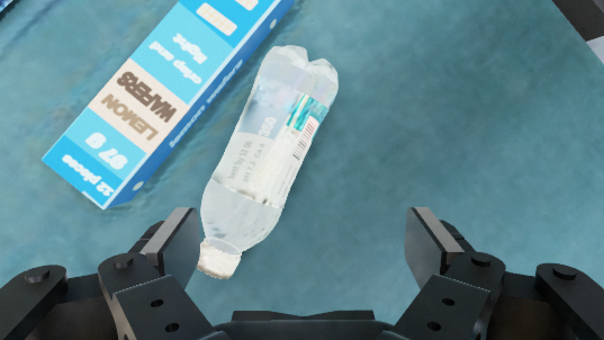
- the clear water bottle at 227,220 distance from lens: 265 millimetres
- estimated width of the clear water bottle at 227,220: 53 millimetres
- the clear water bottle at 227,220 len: 143 millimetres
